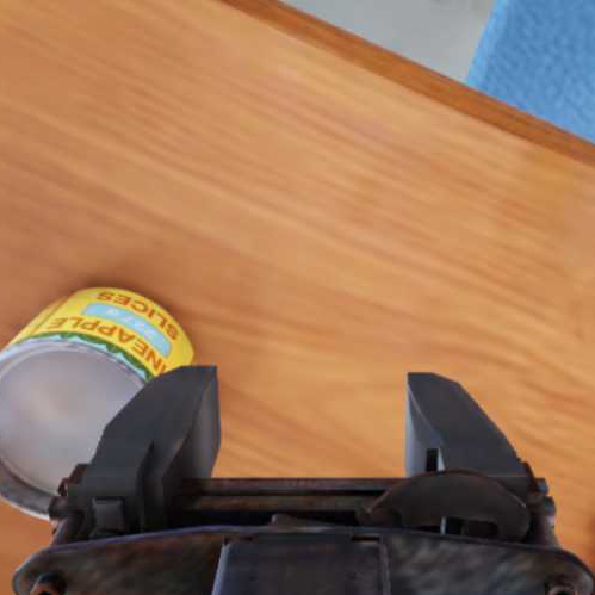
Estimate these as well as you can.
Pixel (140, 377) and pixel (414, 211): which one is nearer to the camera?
Pixel (140, 377).
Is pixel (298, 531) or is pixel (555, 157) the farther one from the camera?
Pixel (555, 157).
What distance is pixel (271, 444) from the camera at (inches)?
~12.1 inches.
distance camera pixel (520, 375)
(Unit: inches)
~11.6 inches.
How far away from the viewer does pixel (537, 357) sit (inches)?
~11.5 inches.
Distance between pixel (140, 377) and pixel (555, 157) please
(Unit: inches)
~6.3 inches.
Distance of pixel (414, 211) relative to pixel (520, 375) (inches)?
~3.1 inches.
